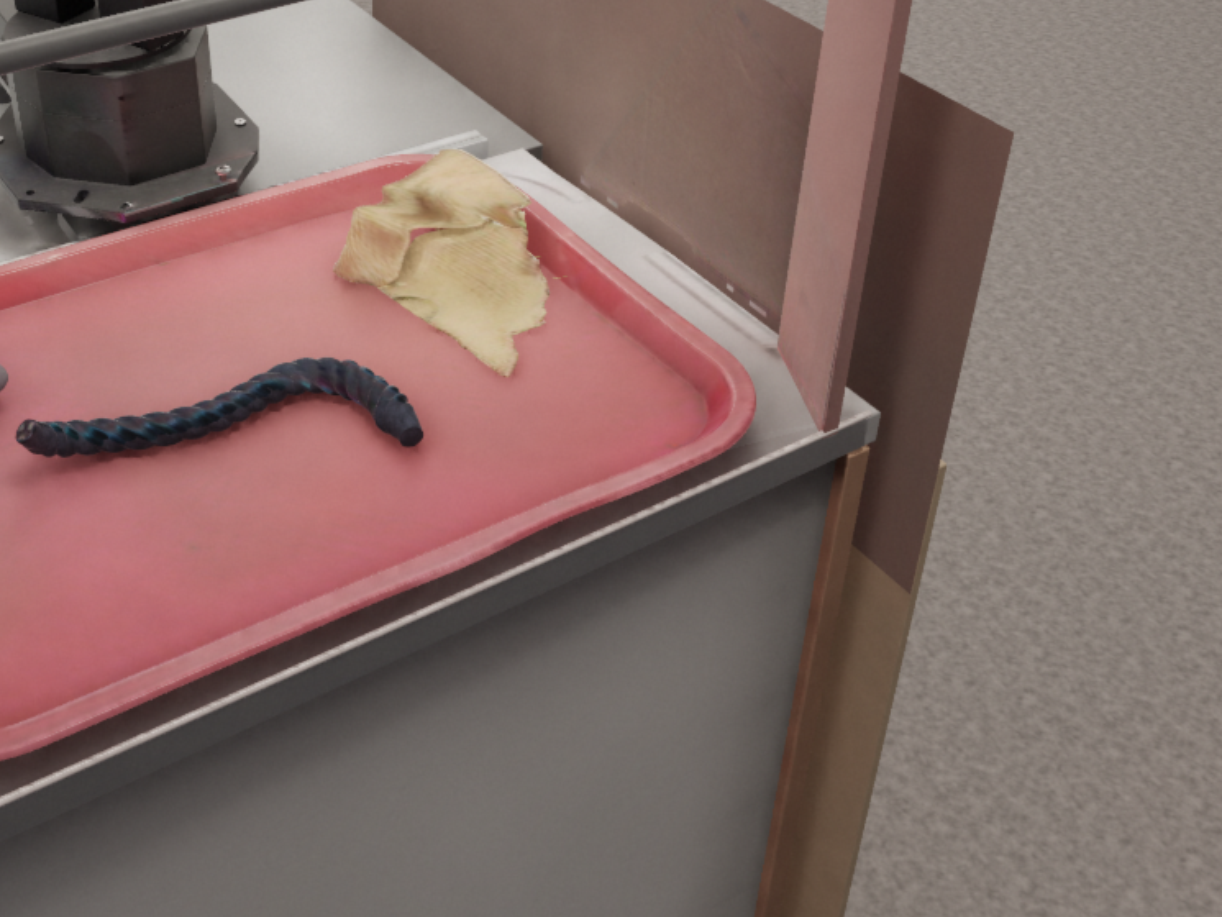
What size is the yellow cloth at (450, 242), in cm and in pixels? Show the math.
True span ≈ 9.7 cm
Endpoints: (382, 201), (546, 301)
Span in the image = √((546 − 382)² + (301 − 201)²) = 192 px
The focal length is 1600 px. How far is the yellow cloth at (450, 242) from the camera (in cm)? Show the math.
Distance from the camera = focal length × true span / span in the image = 1600 × 9.7 / 192 = 80.8 cm
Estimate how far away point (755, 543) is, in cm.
75.0
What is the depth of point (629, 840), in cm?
82.2
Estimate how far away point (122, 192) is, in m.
0.858
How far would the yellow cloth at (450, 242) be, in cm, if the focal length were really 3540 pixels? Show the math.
Distance from the camera = focal length × true span / span in the image = 3540 × 9.7 / 192 = 178.8 cm
